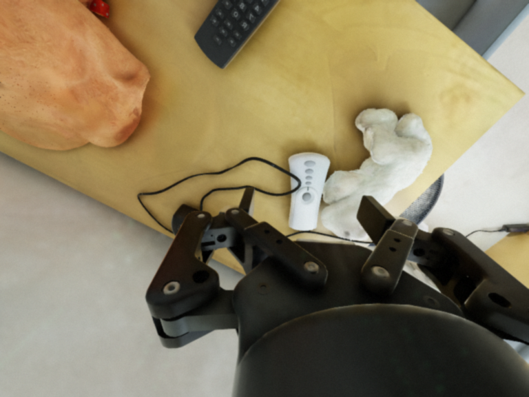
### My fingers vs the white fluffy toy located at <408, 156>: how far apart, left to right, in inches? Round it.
5 right

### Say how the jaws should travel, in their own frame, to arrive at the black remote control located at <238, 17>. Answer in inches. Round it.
3 left, 6 up, 6 forward

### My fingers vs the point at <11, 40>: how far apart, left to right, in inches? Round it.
11 left

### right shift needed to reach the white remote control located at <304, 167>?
yes

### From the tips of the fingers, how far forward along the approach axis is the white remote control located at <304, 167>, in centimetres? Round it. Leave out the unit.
13

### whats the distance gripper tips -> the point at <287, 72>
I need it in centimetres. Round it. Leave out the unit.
20

